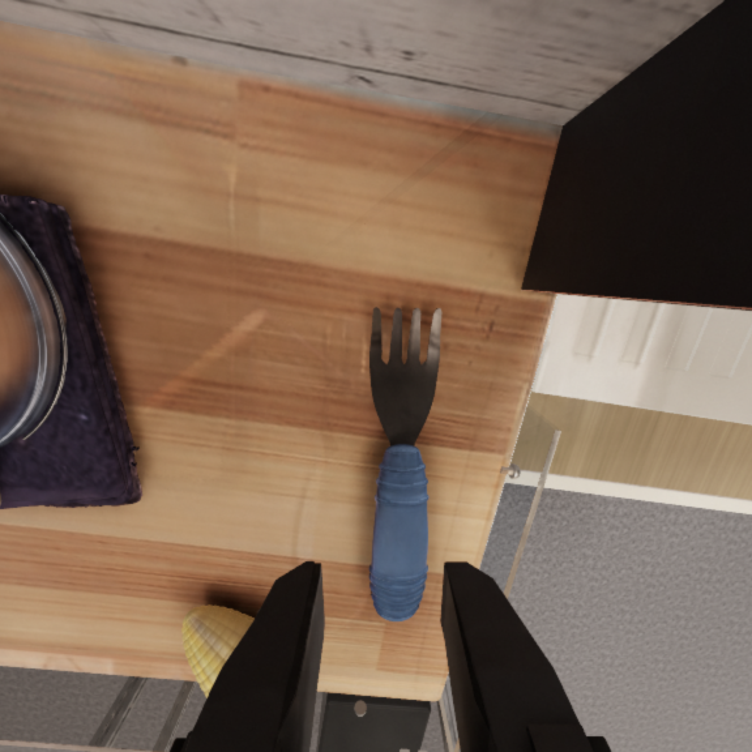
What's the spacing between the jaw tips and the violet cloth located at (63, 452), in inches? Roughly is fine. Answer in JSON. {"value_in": 5}
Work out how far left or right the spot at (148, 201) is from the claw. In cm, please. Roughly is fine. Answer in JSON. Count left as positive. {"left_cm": 7}
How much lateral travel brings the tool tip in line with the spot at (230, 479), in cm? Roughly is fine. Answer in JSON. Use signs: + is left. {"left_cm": 6}
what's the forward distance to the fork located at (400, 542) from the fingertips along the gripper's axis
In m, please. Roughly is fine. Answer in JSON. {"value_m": 0.03}
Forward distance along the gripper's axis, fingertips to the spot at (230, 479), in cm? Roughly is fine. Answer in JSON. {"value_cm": 4}
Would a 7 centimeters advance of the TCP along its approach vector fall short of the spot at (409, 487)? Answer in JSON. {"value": false}
